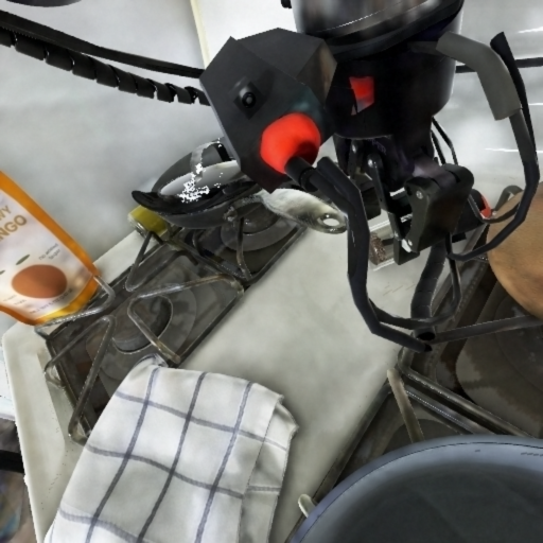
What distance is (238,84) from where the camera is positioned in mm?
118

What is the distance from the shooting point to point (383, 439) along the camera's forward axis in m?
0.205

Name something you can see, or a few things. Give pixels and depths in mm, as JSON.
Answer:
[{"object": "black utensil", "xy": [154, 203], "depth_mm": 373}, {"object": "burner grate", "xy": [179, 361], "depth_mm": 291}]

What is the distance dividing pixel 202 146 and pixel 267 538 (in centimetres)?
38.6

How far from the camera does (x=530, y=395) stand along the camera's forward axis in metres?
0.206

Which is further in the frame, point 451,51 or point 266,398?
point 266,398

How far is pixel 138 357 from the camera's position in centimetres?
34.1

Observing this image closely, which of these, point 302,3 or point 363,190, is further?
point 363,190

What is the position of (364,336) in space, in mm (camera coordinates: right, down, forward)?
(83, 58, 250)

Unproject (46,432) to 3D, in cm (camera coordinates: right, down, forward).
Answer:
(-22.8, 16.3, 28.4)

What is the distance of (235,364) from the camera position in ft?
0.896

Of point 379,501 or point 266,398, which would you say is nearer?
point 379,501

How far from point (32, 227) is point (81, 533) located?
33.1cm

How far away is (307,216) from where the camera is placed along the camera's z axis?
0.202 metres

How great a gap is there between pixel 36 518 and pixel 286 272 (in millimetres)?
306

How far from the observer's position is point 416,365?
0.229m

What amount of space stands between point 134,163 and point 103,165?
4.9 centimetres

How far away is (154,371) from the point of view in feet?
0.768
